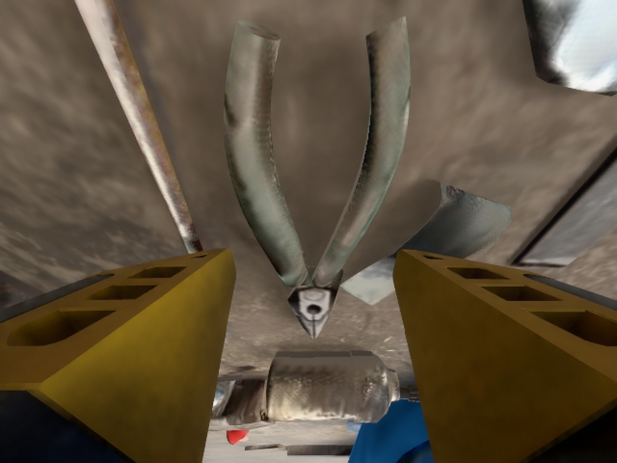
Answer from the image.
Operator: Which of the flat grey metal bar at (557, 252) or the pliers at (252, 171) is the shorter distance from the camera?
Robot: The pliers.
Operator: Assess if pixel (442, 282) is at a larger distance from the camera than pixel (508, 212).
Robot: No.
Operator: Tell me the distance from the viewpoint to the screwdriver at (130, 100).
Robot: 64 mm.
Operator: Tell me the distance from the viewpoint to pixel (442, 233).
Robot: 92 mm.
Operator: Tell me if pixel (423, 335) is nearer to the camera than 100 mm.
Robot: Yes.
